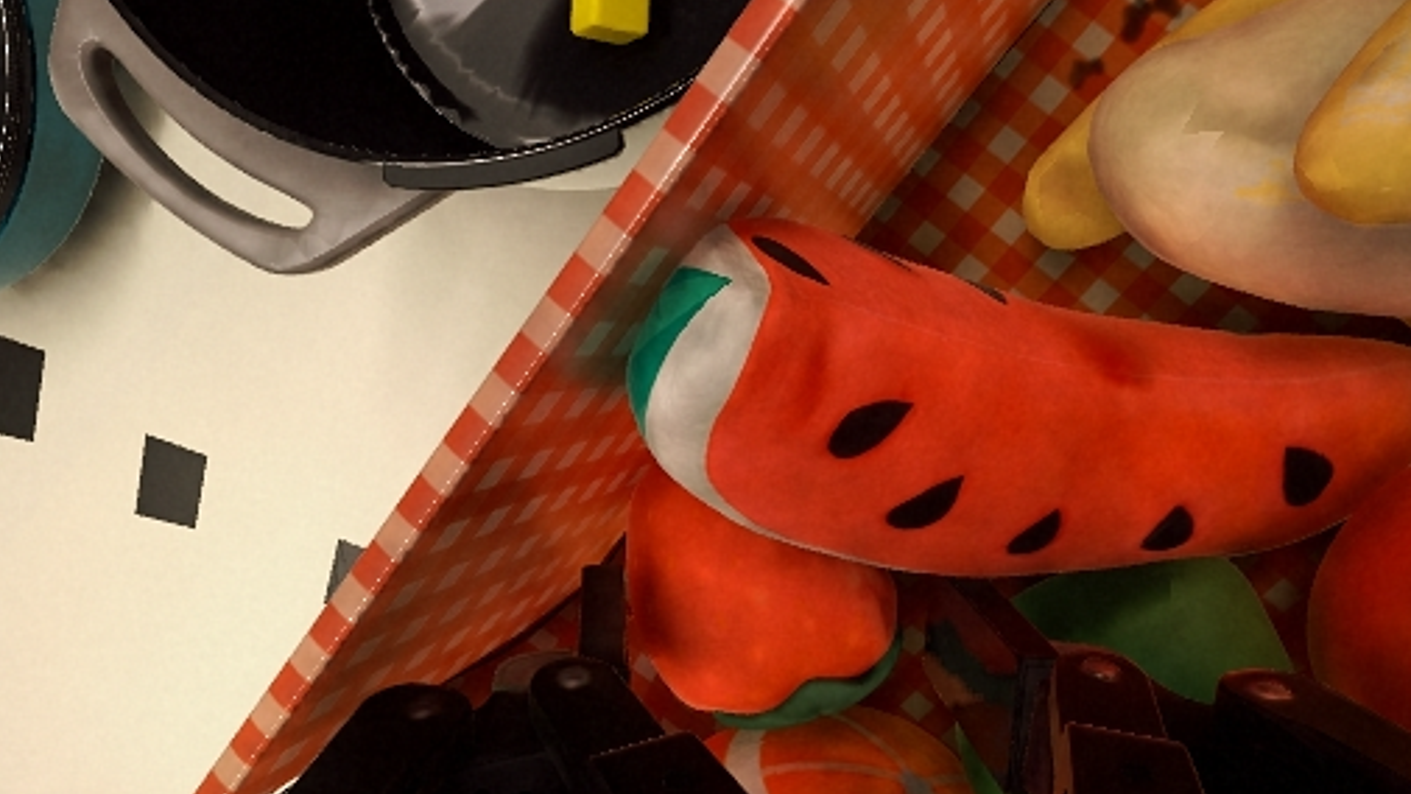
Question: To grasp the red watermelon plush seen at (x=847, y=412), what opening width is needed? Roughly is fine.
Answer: 4 centimetres.

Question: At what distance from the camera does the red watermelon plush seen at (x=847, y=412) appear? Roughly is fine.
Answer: 12 centimetres.

